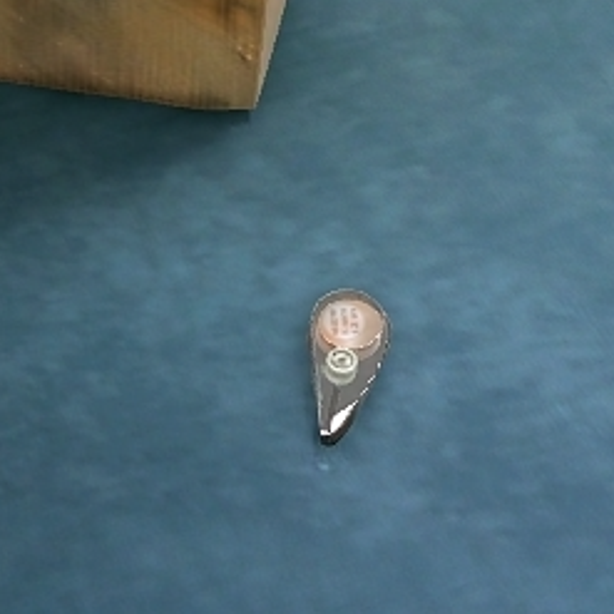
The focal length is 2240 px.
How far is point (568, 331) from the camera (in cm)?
114.8
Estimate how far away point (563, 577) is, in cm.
104.3
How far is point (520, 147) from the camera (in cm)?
123.5
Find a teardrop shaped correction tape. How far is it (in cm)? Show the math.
Location: (346, 346)
Opposite edges: (310, 367), (379, 367)
Apparent span = 379 - 310 = 69 px
Physical span ≈ 3.4 cm
Depth = focal length × physical span / apparent span = 2240 × 3.4 / 69 = 110.4 cm
